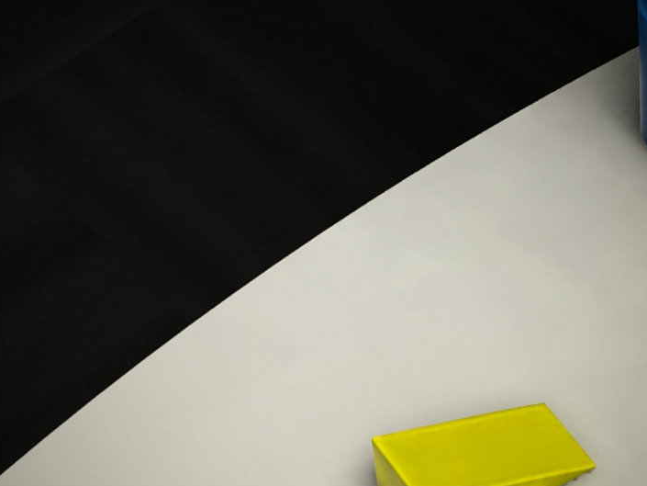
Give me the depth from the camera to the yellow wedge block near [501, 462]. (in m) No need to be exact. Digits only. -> 0.8
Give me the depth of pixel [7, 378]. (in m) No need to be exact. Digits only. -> 1.8
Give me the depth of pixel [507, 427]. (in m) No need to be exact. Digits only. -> 0.8
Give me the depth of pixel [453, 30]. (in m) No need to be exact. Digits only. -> 2.0
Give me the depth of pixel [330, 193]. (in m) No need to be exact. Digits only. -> 1.9
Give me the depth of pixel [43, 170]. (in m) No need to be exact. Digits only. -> 1.9
